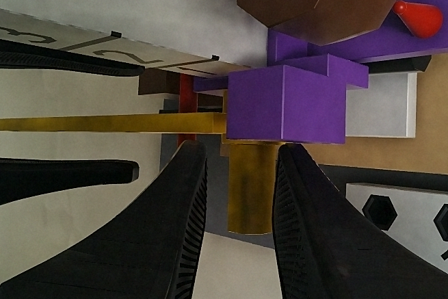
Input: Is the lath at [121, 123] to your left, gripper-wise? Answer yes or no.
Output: Yes.
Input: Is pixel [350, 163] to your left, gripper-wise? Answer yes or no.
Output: No.
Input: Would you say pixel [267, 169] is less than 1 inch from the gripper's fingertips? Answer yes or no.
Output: Yes.
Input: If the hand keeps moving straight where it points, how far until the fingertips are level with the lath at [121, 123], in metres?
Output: 0.037
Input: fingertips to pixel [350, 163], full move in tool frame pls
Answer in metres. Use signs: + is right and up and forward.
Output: 0.037, -0.015, 0.027
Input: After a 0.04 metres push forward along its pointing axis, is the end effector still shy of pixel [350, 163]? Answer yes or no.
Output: No.
